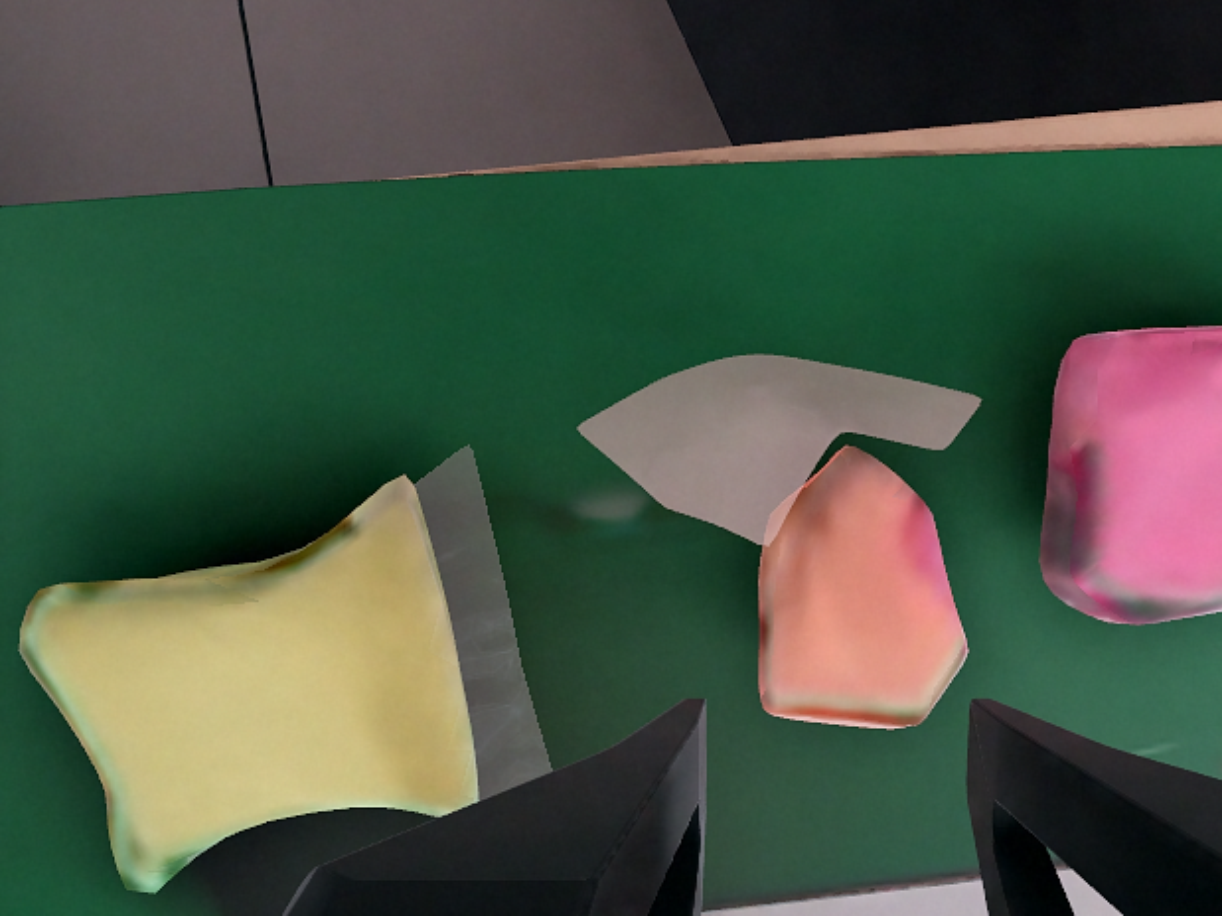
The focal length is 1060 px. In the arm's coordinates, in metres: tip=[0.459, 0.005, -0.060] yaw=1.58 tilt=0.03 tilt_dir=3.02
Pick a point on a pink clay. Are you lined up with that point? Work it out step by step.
Pink clay: at (1201, 528)
Going straight down, the gripper lands at: (824, 662)
Offset right in the picture ≈ 0.056 m
Offset up in the picture ≈ 0.021 m
Picture right, in the arm's axes = (cos(yaw), sin(yaw)) = (cos(1.58), sin(1.58)) = (-0.009, 1.000)
Picture up, in the arm's axes = (-sin(yaw), cos(yaw)) = (-1.000, -0.009)
Move = offset right × picture right + offset up × picture up = 0.056 × (-0.009, 1.000) + 0.021 × (-1.000, -0.009) = (-0.022, 0.056) m
Target = tip + move = (0.459, 0.005) + (-0.022, 0.056) = (0.437, 0.061) m
Length of the move = √((-0.022)² + 0.056²) = 0.060 m
Lined up (within 0.02 m)? 0.060 ≥ 0.02, so no
